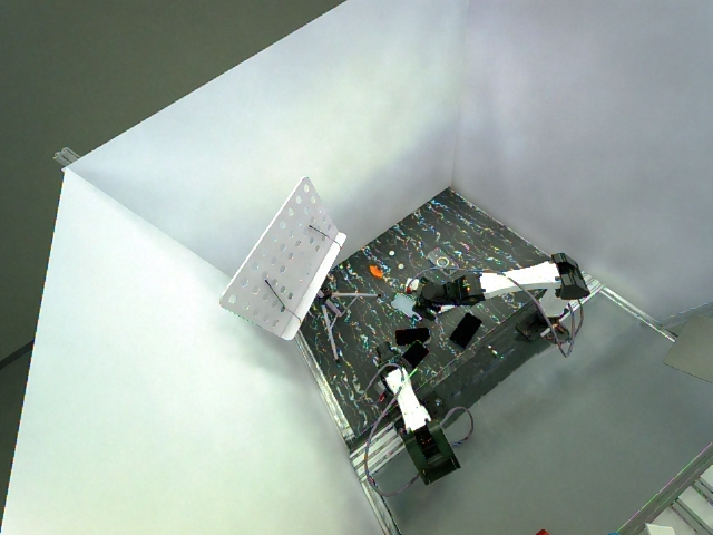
**Question:** Let me know the depth of pixel 363,449.
**Answer:** 93.9 centimetres.

**Question:** Which is nearer in depth, the blue phone case located at 406,309 or the pale lilac music stand located at 306,261?
**Answer:** The pale lilac music stand.

**Question:** distance from the black phone located at 407,339 to the blue phone case located at 406,309?
**Answer:** 13.6 centimetres.

**Question:** Between pixel 320,363 and pixel 565,490, which is nearer the lens?
**Answer:** Pixel 565,490.

**Question:** the depth at the black phone located at 407,339?
**Answer:** 106.7 centimetres.

